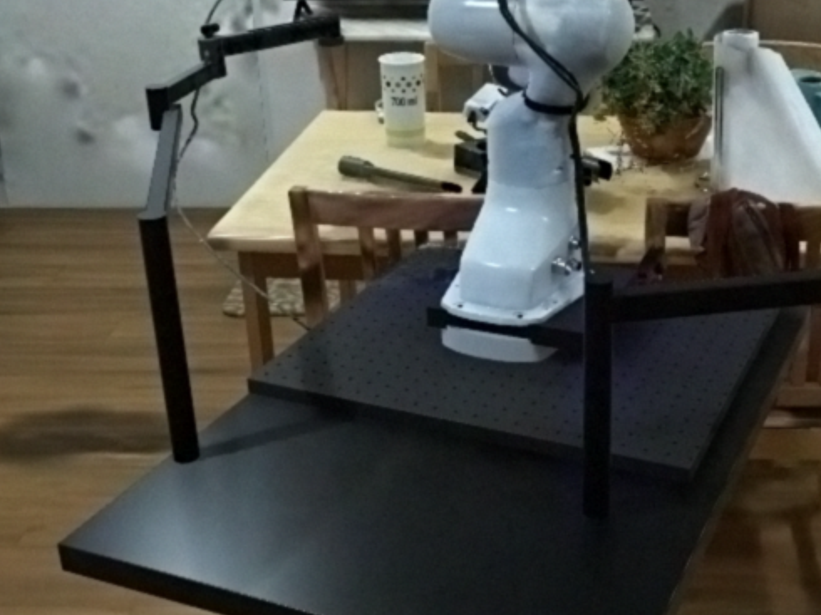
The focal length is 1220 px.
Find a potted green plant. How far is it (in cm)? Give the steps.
Pixel: (676, 128)
Edge pixels: (646, 47), (666, 162)
Size in pixels = sqrt((666 - 646)**2 + (162 - 47)**2) = 117 px
Real size ~ 22.7 cm
Depth = focal length * real size / size in pixels = 1220 * 22.7 / 117 = 236.7 cm
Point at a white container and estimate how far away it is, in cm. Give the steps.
Pixel: (406, 124)
Edge pixels: (401, 51), (404, 149)
Size in pixels = sqrt((404 - 401)**2 + (149 - 51)**2) = 98 px
Real size ~ 19.5 cm
Depth = focal length * real size / size in pixels = 1220 * 19.5 / 98 = 242.8 cm
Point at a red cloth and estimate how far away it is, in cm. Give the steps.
Pixel: (738, 250)
Edge pixels: (688, 236), (797, 227)
Size in pixels = sqrt((797 - 688)**2 + (236 - 227)**2) = 109 px
Real size ~ 16.1 cm
Depth = focal length * real size / size in pixels = 1220 * 16.1 / 109 = 180.2 cm
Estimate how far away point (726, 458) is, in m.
1.320
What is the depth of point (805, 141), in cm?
207.1
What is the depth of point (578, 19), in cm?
139.6
